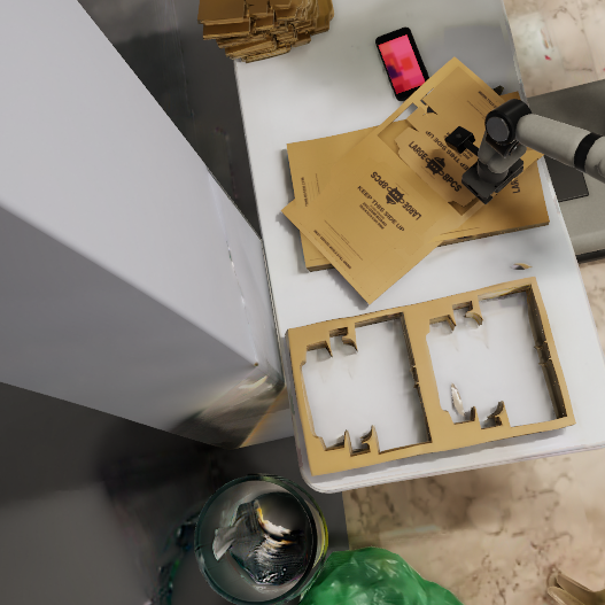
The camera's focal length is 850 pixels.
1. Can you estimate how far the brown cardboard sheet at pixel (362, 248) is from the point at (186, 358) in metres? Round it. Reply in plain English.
Best guess: 0.5 metres.
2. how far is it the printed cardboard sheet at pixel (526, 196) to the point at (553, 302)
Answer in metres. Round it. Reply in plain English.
Looks like 0.2 metres.
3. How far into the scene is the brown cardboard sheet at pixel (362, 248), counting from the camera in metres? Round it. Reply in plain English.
Depth: 1.7 metres.
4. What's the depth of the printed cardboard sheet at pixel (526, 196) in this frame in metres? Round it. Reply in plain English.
Its depth is about 1.7 metres.
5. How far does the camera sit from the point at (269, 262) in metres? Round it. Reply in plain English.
The point at (269, 262) sits about 1.8 metres away.
